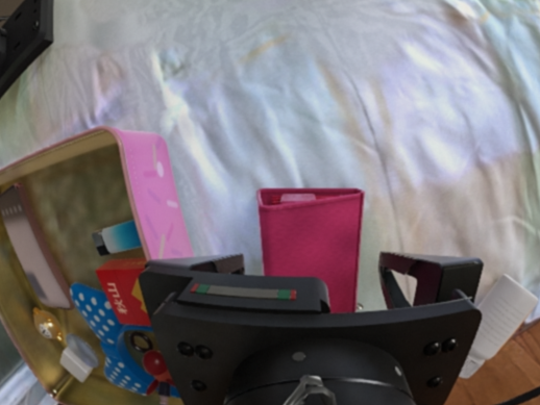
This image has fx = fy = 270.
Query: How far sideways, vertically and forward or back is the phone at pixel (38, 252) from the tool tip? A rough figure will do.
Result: 29 cm to the left, then 3 cm down, then 1 cm forward
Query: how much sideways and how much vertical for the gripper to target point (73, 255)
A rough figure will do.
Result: 23 cm to the left, then 2 cm down
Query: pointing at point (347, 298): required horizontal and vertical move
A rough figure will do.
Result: 2 cm to the right, then 3 cm down
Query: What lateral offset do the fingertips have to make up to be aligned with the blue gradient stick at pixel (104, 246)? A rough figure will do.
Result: 17 cm to the left
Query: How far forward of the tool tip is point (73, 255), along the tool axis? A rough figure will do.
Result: 2 cm
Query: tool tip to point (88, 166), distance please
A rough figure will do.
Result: 20 cm
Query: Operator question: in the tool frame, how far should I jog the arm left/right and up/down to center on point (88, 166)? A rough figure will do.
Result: 19 cm to the left, then 6 cm up
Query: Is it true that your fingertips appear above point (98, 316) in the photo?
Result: yes
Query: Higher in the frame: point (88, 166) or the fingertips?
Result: point (88, 166)
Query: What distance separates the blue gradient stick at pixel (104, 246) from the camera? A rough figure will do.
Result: 18 cm
